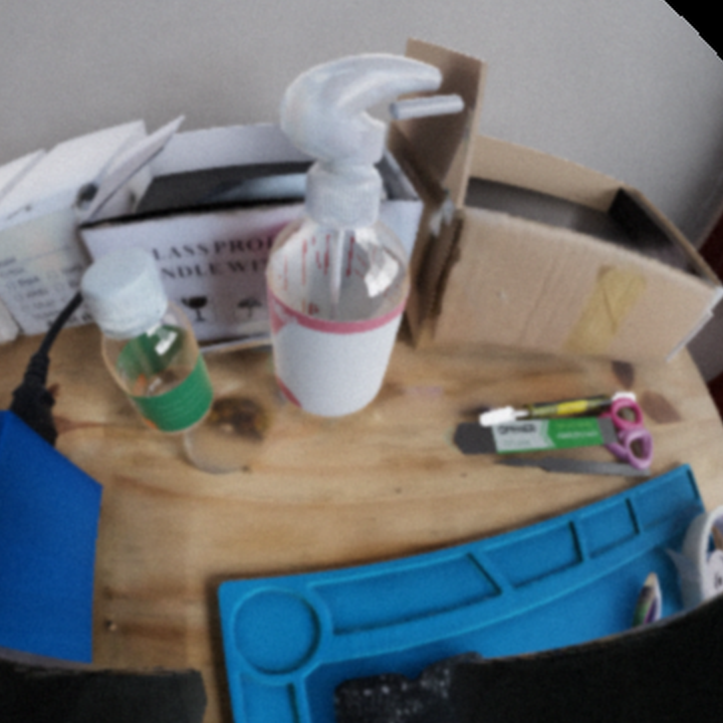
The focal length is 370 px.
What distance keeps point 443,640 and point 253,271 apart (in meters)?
0.210

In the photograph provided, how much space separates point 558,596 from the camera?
156 millimetres

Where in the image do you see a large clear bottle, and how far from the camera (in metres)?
(321, 315), 0.138 metres

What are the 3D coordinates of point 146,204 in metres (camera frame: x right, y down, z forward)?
(-0.142, -0.114, 0.212)

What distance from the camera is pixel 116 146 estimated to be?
0.694ft

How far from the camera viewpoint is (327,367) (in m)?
0.162

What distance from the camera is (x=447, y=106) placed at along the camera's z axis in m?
0.103

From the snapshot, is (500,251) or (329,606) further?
(500,251)

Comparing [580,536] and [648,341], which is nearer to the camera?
[580,536]

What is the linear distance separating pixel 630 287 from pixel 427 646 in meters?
0.249

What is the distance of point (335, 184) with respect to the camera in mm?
114

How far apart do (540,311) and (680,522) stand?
0.188m

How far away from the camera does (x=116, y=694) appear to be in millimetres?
26

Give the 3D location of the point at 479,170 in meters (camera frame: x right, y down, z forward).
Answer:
(0.107, -0.169, 0.292)

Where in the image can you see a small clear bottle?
(176, 367)

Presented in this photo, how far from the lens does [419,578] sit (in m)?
0.157

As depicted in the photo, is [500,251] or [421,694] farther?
[500,251]

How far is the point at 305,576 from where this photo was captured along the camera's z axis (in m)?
0.148

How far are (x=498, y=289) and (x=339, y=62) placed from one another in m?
0.157

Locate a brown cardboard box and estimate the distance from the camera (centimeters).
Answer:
[467,259], 19.3 centimeters
